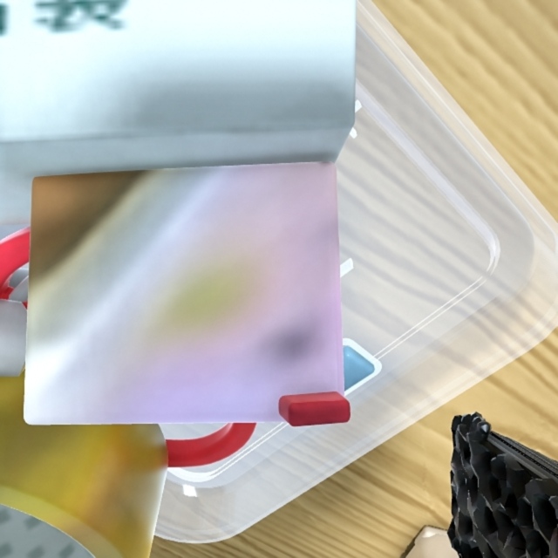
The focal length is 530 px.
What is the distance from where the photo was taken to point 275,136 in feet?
0.25

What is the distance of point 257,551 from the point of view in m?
0.27

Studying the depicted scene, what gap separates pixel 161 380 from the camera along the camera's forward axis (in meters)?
0.08

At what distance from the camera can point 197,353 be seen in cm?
8.4

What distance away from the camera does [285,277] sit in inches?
3.31

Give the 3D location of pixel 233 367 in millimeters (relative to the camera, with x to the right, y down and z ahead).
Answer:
(-7, 14, 83)

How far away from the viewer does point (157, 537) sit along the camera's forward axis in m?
0.27

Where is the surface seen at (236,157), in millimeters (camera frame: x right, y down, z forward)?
(-7, -20, 85)

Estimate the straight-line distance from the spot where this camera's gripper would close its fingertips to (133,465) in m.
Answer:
0.07

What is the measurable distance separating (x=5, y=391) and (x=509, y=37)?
159 millimetres

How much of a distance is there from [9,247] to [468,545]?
12.1cm

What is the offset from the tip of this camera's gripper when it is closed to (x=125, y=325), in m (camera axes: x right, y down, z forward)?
(-0.014, -0.020, 0.002)

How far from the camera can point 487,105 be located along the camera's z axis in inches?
6.01

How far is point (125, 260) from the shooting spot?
0.09 metres

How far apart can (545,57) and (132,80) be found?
4.84 inches

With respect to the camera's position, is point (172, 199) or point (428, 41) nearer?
point (172, 199)

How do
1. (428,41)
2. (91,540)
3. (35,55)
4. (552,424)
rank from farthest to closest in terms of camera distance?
1. (552,424)
2. (428,41)
3. (91,540)
4. (35,55)

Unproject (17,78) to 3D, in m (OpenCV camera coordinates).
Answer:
(-0.036, -0.027, 0.072)

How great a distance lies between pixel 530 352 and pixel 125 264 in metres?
0.17

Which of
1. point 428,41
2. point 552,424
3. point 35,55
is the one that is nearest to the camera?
point 35,55

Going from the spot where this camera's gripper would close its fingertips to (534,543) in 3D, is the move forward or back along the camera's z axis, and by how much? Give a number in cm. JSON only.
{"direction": "back", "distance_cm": 2.7}

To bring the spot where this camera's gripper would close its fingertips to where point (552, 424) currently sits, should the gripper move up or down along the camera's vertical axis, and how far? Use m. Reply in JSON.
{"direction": "down", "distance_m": 0.031}

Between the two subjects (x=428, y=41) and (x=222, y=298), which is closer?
(x=222, y=298)

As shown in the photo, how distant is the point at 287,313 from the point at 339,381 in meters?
0.01

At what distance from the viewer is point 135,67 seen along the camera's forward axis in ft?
0.24

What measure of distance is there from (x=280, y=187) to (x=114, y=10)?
0.03 metres

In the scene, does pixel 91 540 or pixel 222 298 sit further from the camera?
pixel 91 540
